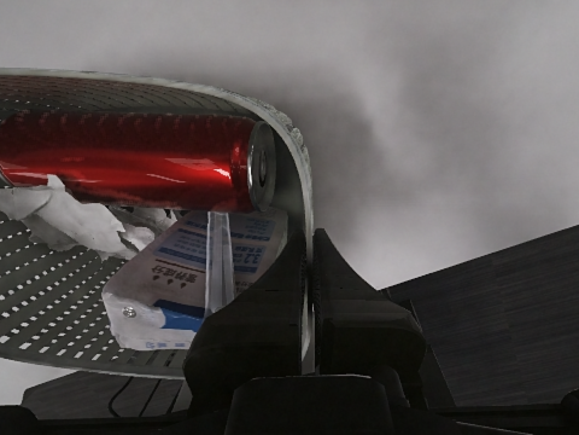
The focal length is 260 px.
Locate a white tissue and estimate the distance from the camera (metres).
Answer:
(47, 218), 0.167 metres

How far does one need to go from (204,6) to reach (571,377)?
2020 mm

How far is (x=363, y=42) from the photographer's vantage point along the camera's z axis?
15.6 cm

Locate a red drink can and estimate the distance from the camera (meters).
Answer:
(145, 143), 0.142 meters

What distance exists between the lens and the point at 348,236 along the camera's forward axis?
215 millimetres

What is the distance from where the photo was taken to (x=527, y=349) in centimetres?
111.6

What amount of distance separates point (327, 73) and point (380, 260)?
153 millimetres

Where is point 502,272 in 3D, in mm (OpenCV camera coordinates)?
(903, 231, 976)

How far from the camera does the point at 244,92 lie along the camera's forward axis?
184 millimetres

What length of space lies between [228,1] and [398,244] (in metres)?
0.208

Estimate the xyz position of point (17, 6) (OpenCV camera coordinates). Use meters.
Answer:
(-0.173, -0.137, 0.191)

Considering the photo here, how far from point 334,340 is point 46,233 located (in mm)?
214

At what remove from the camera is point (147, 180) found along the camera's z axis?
0.479ft

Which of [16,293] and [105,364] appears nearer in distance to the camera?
[105,364]

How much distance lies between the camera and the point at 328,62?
16.5 centimetres

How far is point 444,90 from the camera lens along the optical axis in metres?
0.157

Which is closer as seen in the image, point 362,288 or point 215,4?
point 362,288

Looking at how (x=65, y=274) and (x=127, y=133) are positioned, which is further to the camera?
(x=65, y=274)

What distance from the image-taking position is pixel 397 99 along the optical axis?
165 millimetres
